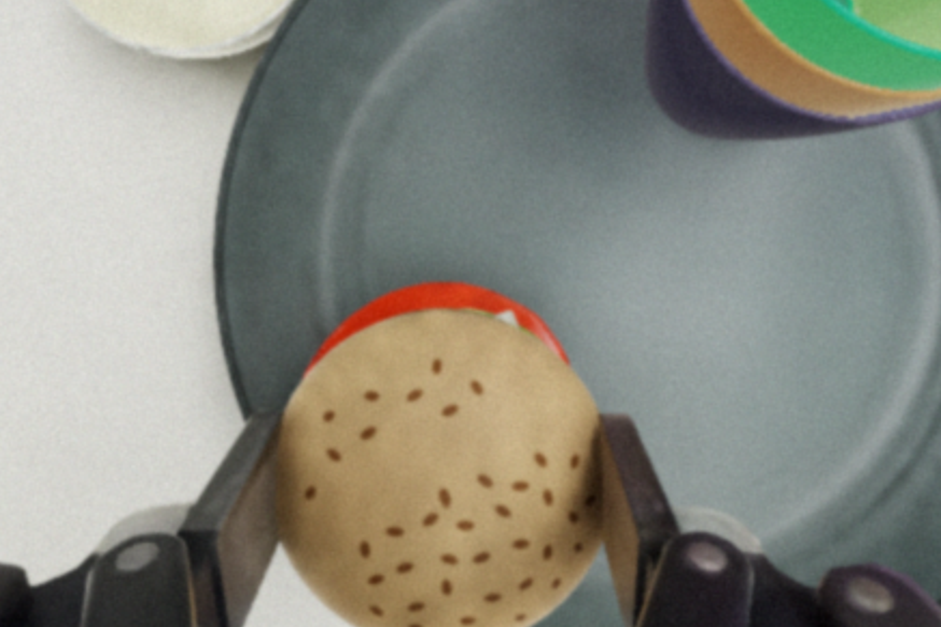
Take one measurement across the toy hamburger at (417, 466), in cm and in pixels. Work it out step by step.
Actual size: about 6.1 cm
Edge pixels: (275, 466), (602, 466)
Size in the image = 602 - 275 = 327 px
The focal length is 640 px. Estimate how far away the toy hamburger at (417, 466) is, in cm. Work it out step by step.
Distance = focal length * actual size / size in the image = 640 * 6.1 / 327 = 11.9 cm
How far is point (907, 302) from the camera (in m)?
0.21
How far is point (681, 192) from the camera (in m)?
0.21
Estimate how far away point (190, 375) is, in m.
0.21
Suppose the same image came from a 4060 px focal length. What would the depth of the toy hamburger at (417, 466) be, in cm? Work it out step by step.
Distance = focal length * actual size / size in the image = 4060 * 6.1 / 327 = 75.7 cm
